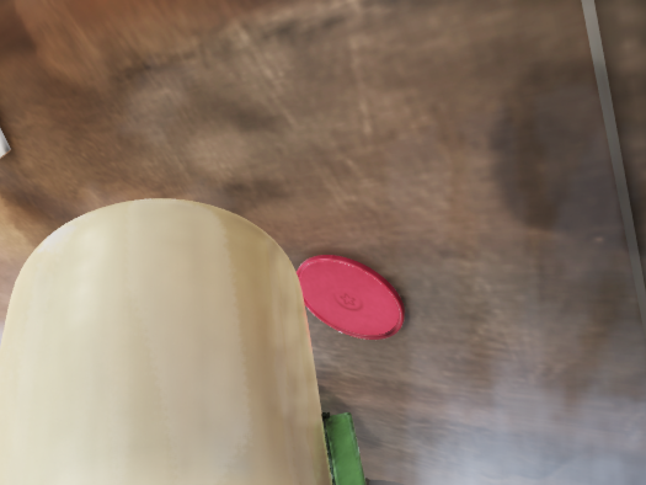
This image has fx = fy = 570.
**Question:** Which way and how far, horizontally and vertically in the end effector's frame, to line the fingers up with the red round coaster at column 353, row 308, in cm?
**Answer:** right: 5.5 centimeters / down: 7.9 centimeters

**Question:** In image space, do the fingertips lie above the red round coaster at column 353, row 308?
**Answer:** no

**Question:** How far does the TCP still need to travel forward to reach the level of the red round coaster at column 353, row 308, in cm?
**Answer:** 27.9 centimeters

